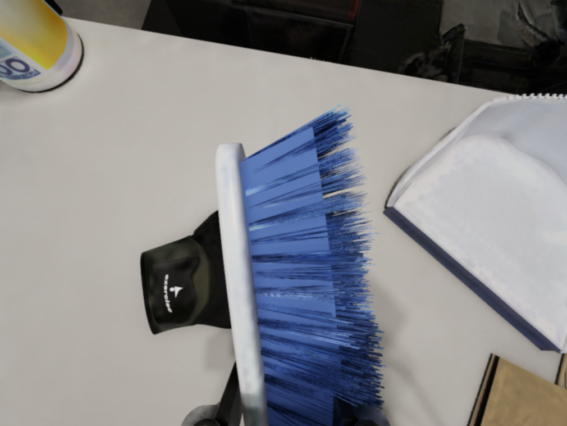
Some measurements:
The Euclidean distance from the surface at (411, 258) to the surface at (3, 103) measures 21.6 inches.
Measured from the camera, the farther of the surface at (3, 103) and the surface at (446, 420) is the surface at (3, 103).
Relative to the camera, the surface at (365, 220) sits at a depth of 9.0 inches.
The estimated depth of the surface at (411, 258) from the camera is 8.8 inches.
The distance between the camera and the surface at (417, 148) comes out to 9.5 inches.
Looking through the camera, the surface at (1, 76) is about 8.8 inches away.
